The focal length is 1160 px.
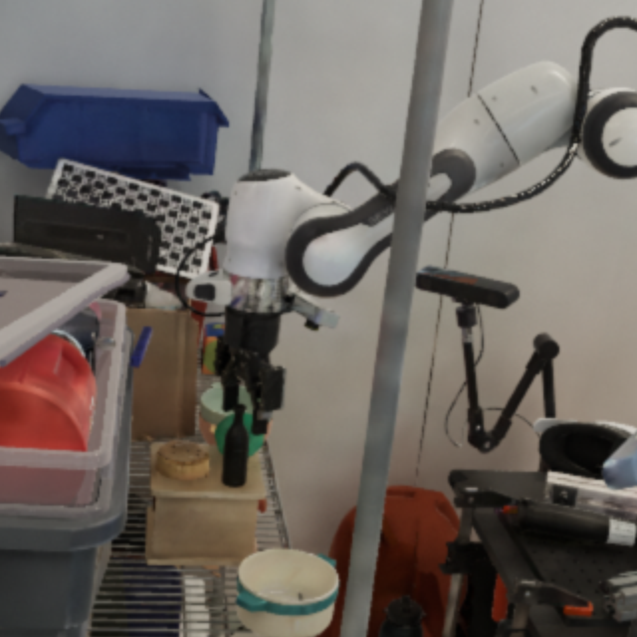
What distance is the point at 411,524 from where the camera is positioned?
2420mm

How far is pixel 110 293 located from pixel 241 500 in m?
0.518

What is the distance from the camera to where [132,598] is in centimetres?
209.5

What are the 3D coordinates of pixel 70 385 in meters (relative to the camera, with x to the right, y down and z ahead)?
(-0.253, 0.068, 1.200)

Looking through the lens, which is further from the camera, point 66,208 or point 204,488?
point 66,208

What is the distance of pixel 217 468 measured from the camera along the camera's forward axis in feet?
5.167

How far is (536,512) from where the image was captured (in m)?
1.600

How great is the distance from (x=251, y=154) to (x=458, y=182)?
0.896 metres

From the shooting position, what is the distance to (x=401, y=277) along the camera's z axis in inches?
37.48

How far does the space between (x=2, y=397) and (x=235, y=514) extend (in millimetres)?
512

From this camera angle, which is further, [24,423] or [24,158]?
[24,158]

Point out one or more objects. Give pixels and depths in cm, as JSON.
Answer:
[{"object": "white pot", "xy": [271, 578], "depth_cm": 148.9}, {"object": "blue plastic bin", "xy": [162, 132], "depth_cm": 216.1}]

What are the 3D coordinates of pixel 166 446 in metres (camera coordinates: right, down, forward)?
(-0.201, 0.170, 1.546)

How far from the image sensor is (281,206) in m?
1.481

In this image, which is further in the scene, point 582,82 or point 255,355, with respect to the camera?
point 255,355

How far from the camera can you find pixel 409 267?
37.41 inches

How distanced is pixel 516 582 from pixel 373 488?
1.583 feet

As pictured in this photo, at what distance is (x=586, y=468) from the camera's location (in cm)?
182.3
